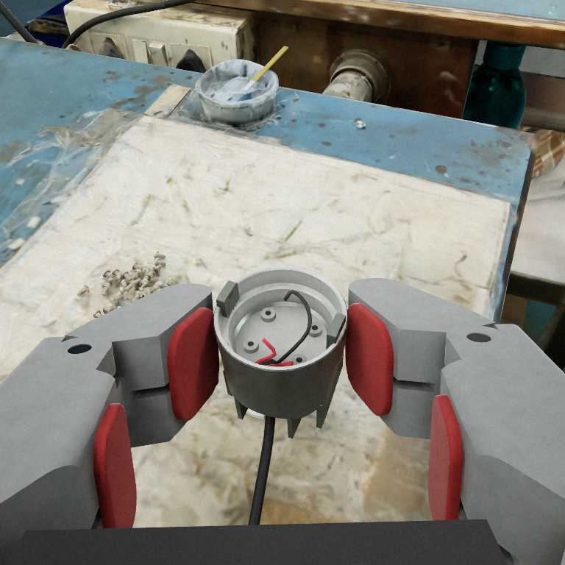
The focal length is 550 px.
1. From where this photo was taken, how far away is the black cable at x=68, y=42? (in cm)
I'd say 67.4 centimeters.
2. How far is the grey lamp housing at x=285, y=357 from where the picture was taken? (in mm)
Its depth is about 179 millimeters.
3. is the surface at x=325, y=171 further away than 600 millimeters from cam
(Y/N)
N
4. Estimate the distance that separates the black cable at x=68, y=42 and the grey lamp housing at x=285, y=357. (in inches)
Somewhere around 25.3 inches.
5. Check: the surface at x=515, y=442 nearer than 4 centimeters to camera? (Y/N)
N
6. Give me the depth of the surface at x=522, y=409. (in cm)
Close to 10.9 centimeters.
